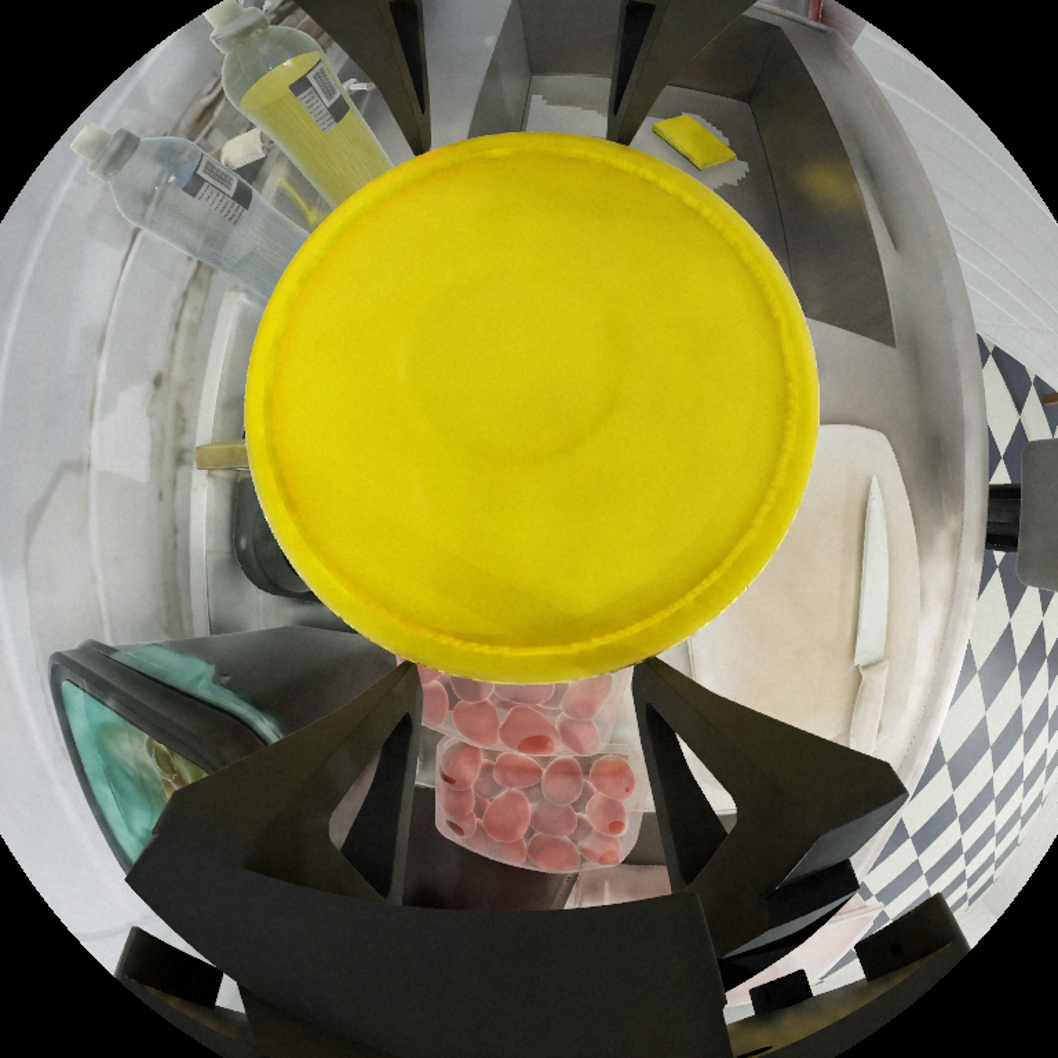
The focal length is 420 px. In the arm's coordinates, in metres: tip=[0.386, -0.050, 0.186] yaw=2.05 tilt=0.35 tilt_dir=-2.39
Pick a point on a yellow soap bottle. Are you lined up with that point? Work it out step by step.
Yellow soap bottle: at (349, 157)
Where the gripper would land: (544, 594)
Offset right in the image ≈ -0.109 m
Offset up in the image ≈ 0.274 m
Image right, in the arm's axes = (cos(yaw), sin(yaw)) = (cos(2.05), sin(2.05)) = (-0.461, 0.887)
Image up, in the arm's axes = (-sin(yaw), cos(yaw)) = (-0.887, -0.461)
Move = offset right × image right + offset up × image up = -0.109 × (-0.461, 0.887) + 0.274 × (-0.887, -0.461) = (-0.193, -0.223) m
Target = tip + move = (0.386, -0.050) + (-0.193, -0.223) = (0.193, -0.273) m
Distance to move = √((-0.193)² + (-0.223)²) = 0.295 m
Lined up (within 0.02 m)? 0.295 ≥ 0.02, so no
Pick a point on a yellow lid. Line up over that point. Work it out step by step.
Yellow lid: at (547, 375)
Where the gripper would land: (544, 594)
Offset right in the image ≈ 0.008 m
Offset up in the image ≈ 0.078 m
Image right, in the arm's axes = (cos(yaw), sin(yaw)) = (cos(2.05), sin(2.05)) = (-0.461, 0.887)
Image up, in the arm's axes = (-sin(yaw), cos(yaw)) = (-0.887, -0.461)
Move = offset right × image right + offset up × image up = 0.008 × (-0.461, 0.887) + 0.078 × (-0.887, -0.461) = (-0.073, -0.029) m
Target = tip + move = (0.386, -0.050) + (-0.073, -0.029) = (0.313, -0.079) m
Distance to move = √((-0.073)² + (-0.029)²) = 0.079 m
Lined up to begin with (within 0.02 m)? 0.079 ≥ 0.02, so no
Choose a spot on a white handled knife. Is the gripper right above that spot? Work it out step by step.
White handled knife: at (865, 637)
Where the gripper would land: (544, 594)
Offset right in the image ≈ 0.255 m
Offset up in the image ≈ -0.065 m
Image right, in the arm's axes = (cos(yaw), sin(yaw)) = (cos(2.05), sin(2.05)) = (-0.461, 0.887)
Image up, in the arm's axes = (-sin(yaw), cos(yaw)) = (-0.887, -0.461)
Move = offset right × image right + offset up × image up = 0.255 × (-0.461, 0.887) + (-0.065) × (-0.887, -0.461) = (-0.060, 0.256) m
Target = tip + move = (0.386, -0.050) + (-0.060, 0.256) = (0.326, 0.206) m
Distance to move = √((-0.060)² + 0.256²) = 0.263 m
Lined up (within 0.02 m)? 0.263 ≥ 0.02, so no
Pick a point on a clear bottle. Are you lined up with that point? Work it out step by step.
Clear bottle: at (229, 214)
Where the gripper would land: (544, 594)
Offset right in the image ≈ -0.159 m
Offset up in the image ≈ 0.217 m
Image right, in the arm's axes = (cos(yaw), sin(yaw)) = (cos(2.05), sin(2.05)) = (-0.461, 0.887)
Image up, in the arm's axes = (-sin(yaw), cos(yaw)) = (-0.887, -0.461)
Move = offset right × image right + offset up × image up = -0.159 × (-0.461, 0.887) + 0.217 × (-0.887, -0.461) = (-0.119, -0.241) m
Target = tip + move = (0.386, -0.050) + (-0.119, -0.241) = (0.267, -0.291) m
Distance to move = √((-0.119)² + (-0.241)²) = 0.269 m
Lined up (within 0.02 m)? 0.269 ≥ 0.02, so no
